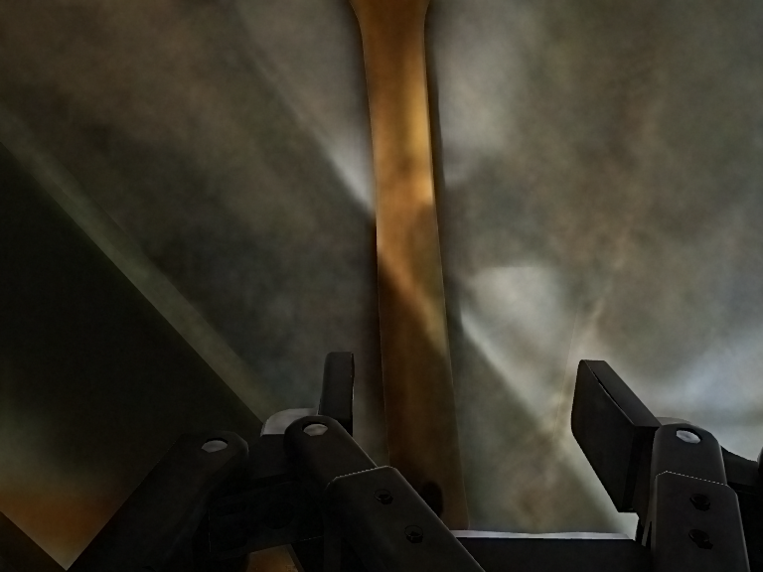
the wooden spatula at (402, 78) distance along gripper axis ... 3.2 inches
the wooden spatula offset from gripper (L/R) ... 0.5 inches to the left
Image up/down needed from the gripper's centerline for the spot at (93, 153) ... Up
